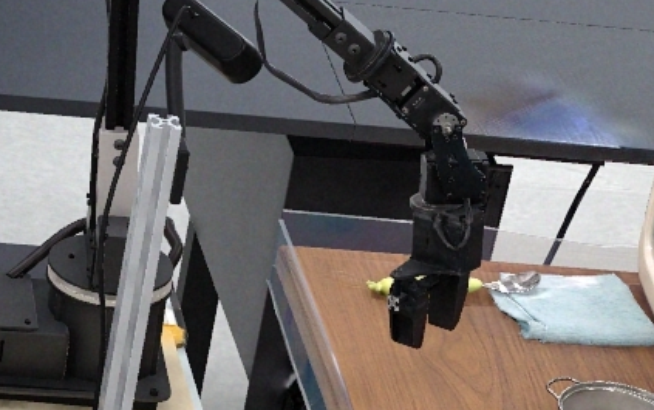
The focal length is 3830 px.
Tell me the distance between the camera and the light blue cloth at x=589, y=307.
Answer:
Approximately 3.13 m.
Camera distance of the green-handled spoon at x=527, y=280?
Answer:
Depth: 3.14 m.
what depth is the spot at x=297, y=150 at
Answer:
That's 3.40 m.
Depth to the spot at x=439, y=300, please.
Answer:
Depth: 2.90 m.
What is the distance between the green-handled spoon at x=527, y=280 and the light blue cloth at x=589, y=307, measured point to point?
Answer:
Around 0.06 m.
